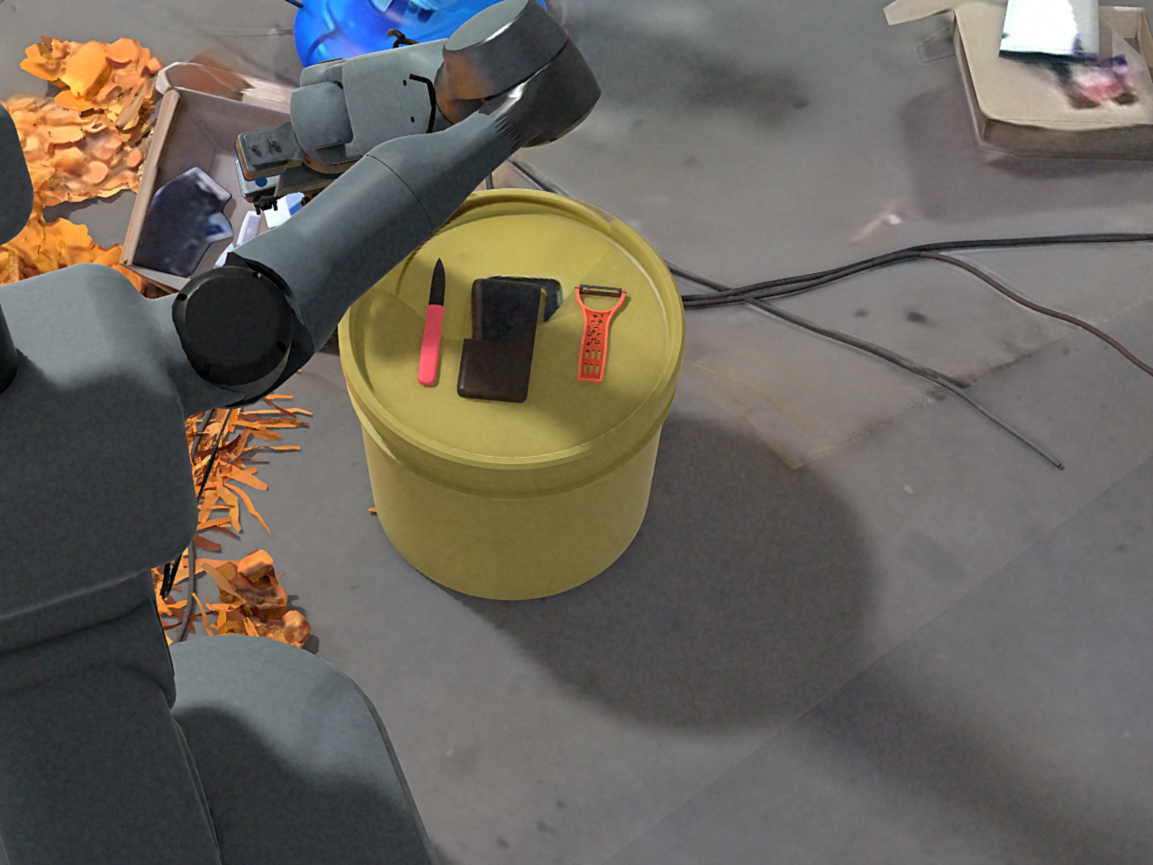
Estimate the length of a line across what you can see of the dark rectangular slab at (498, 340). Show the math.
Physical size ≈ 7.1 cm
Edges: (464, 336), (534, 345)
Size in pixels = √((534 - 464)² + (345 - 336)²) = 71 px
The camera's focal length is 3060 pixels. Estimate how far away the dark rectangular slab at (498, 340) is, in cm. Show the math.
Distance = focal length · physical size / size in pixels = 3060 · 7.1 / 71 = 306.0 cm
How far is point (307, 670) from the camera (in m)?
2.907
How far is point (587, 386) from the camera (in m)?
3.083
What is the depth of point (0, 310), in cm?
238.4
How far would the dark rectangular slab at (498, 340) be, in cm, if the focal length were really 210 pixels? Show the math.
Distance = focal length · physical size / size in pixels = 210 · 7.1 / 71 = 21.0 cm
